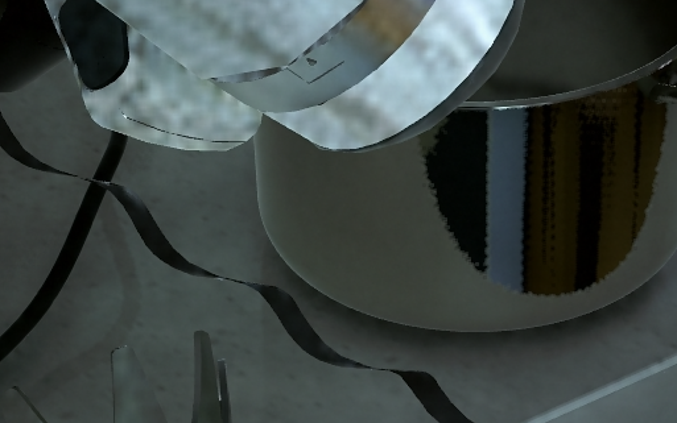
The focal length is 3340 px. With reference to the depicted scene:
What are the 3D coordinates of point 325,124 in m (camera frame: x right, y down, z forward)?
(-0.004, -0.024, 0.936)

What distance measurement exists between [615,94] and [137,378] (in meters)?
0.522

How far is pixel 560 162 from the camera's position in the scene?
1.123m

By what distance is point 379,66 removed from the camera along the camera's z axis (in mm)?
914

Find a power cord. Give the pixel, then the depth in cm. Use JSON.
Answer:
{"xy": [1, 345], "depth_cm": 114.5}

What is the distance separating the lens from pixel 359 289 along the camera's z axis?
3.813 feet

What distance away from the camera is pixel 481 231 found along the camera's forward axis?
1.133 metres

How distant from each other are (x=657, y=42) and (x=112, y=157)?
206 mm

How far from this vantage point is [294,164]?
1.156m

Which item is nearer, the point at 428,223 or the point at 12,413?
the point at 12,413

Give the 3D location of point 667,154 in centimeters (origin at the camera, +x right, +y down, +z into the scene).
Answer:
(11.4, -2.0, 115.5)

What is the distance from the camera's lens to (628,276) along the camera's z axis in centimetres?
116.7

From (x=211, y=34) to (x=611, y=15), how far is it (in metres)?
0.373

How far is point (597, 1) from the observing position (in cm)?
125.0

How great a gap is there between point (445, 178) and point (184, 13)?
24.4 cm

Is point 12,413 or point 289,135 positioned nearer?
point 12,413

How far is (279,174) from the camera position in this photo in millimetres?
1170

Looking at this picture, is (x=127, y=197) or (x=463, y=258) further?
(x=463, y=258)
